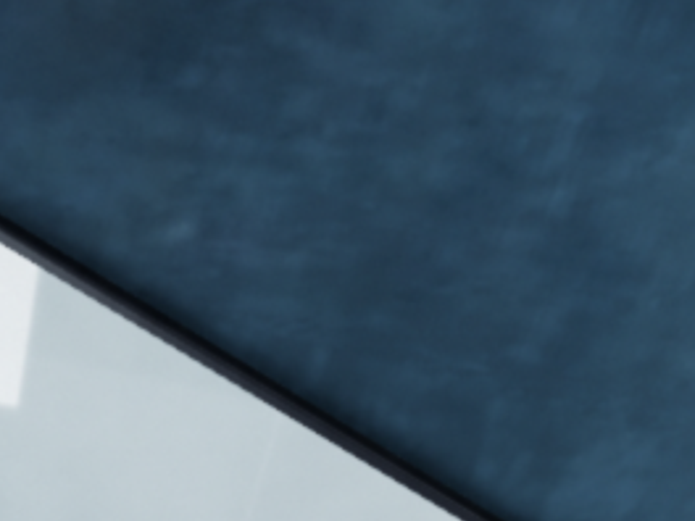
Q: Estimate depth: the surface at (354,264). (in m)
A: Roughly 0.260 m from the viewpoint.
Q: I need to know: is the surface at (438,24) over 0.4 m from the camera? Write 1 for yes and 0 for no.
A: 0
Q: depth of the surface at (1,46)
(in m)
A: Depth: 0.227 m.
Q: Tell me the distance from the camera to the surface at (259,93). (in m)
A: I'd estimate 0.237 m.
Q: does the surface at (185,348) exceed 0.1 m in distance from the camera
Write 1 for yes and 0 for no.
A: 1
